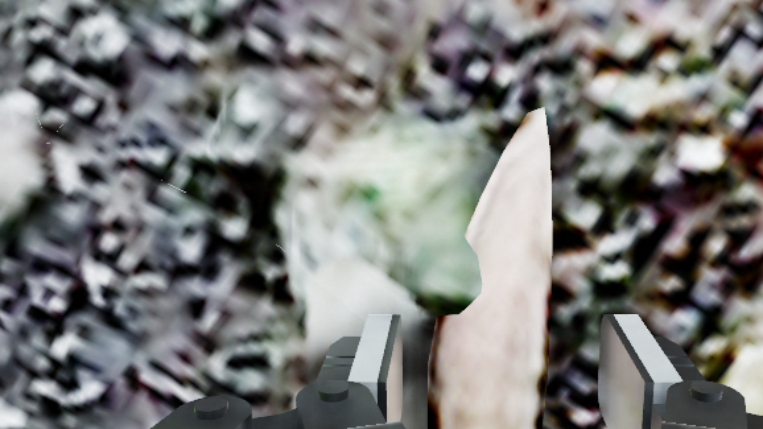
Along the line the hand is pointing, how far ahead of the fingertips does the spot at pixel (514, 364) lie? Report lengths in mm. Leave out the unit.
Answer:
5
Measure how far the spot at pixel (533, 316) sits above or below the gripper's centerline in the wrist view. Report lengths in mm. Leave out the unit. Use signs: + is up.
Answer:
+9
In 3D, how far are the fingertips from the spot at pixel (514, 302)? Report lengths in mm. Leave out the unit.
Answer:
13
lateral delta fingertips to the spot at pixel (514, 364)
Report lengths in mm. Leave out the unit. Positive means right.
Answer:
+3
